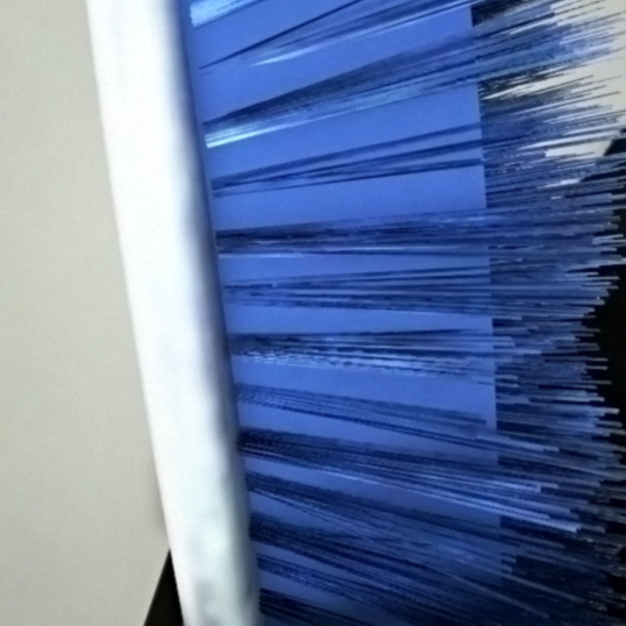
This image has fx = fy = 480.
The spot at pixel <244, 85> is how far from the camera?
Approximately 59 millimeters
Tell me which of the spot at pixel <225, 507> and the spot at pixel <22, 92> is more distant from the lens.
The spot at pixel <22, 92>
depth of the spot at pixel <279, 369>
Approximately 73 millimeters
